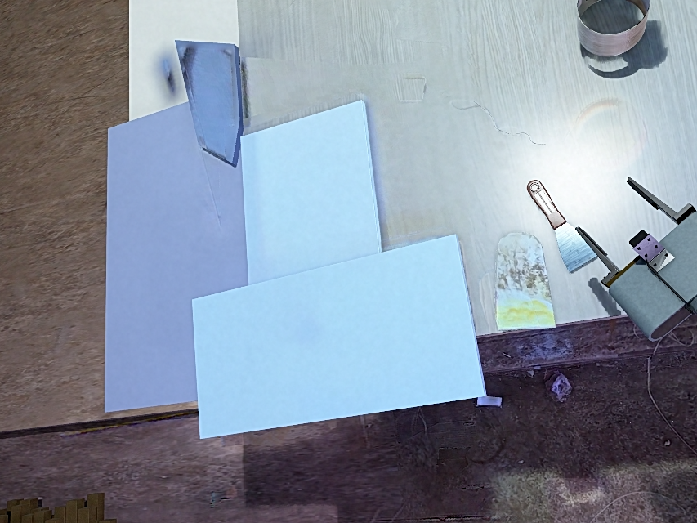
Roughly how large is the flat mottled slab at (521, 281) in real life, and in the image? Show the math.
Actual size ≈ 17.3 cm
Endpoints: (517, 232), (526, 329)
Size in pixels = √((526 - 517)² + (329 - 232)²) = 97 px
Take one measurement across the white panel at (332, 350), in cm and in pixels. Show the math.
Actual size ≈ 28.6 cm
Endpoints: (320, 267), (343, 417)
Size in pixels = √((343 - 320)² + (417 - 267)²) = 152 px
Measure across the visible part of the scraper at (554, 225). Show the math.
Actual size ≈ 16.3 cm
Endpoints: (527, 190), (583, 263)
Size in pixels = √((583 - 527)² + (263 - 190)²) = 92 px
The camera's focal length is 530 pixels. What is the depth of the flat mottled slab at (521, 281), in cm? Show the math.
Distance = focal length × actual size / size in pixels = 530 × 17.3 / 97 = 94.5 cm
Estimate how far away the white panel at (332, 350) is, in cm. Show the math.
Distance = focal length × actual size / size in pixels = 530 × 28.6 / 152 = 99.7 cm
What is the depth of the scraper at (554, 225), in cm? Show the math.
Distance = focal length × actual size / size in pixels = 530 × 16.3 / 92 = 93.9 cm
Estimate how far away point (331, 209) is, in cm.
107.6
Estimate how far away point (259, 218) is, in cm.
113.2
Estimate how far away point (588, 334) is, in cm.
179.3
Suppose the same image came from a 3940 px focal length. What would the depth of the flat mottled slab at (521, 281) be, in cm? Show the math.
Distance = focal length × actual size / size in pixels = 3940 × 17.3 / 97 = 702.7 cm
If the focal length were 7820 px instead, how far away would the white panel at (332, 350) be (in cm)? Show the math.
Distance = focal length × actual size / size in pixels = 7820 × 28.6 / 152 = 1471.4 cm
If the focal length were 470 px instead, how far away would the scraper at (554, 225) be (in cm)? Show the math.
Distance = focal length × actual size / size in pixels = 470 × 16.3 / 92 = 83.3 cm
